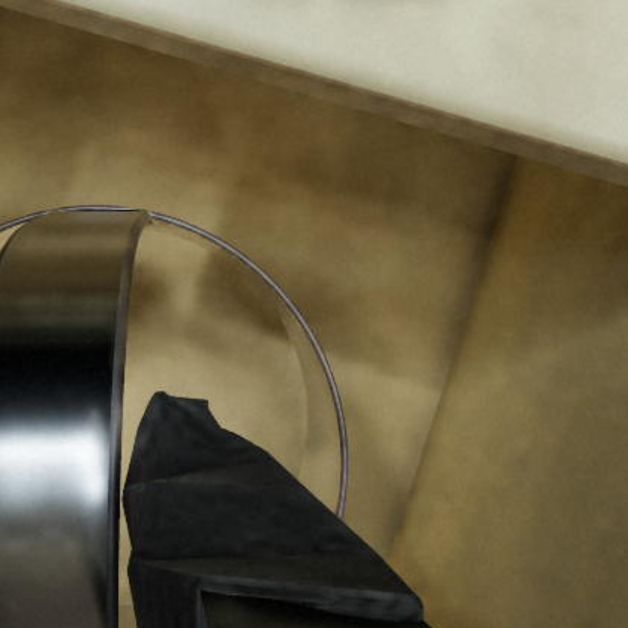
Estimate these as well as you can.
### Could you estimate how far the metal kitchenware at <56, 477> is from the camera (mm)?
71 millimeters

### quick q: the spot at <612, 576> under 140 millimeters from the cam?
Yes

### How far is the spot at <224, 186> located from the metal kitchenware at <56, 477> (mm)?
108 millimeters

### For my depth test, please say which of the spot at <224, 186> and the spot at <478, 128> is the farther object.
The spot at <224, 186>

### Is the spot at <44, 414> set back farther from the camera than the spot at <201, 119>?
No

### The spot at <465, 316> — depth (mm)?
180 millimeters

### Estimate depth: the spot at <66, 48>. In mm, please.
168 millimeters

